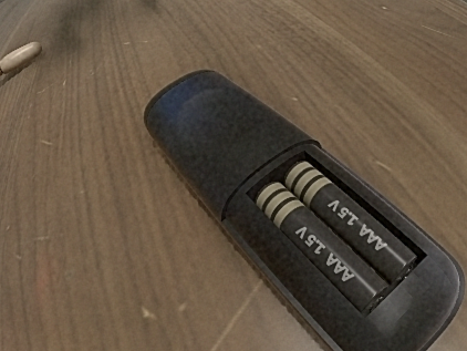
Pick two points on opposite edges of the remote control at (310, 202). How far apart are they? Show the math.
True span ≈ 3.9 cm
Edge pixels: (251, 262), (346, 167)
Apparent span = √((346 − 251)² + (262 − 167)²) = 134 px
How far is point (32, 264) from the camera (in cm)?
12.2
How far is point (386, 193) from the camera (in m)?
0.108
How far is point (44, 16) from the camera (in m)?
0.362
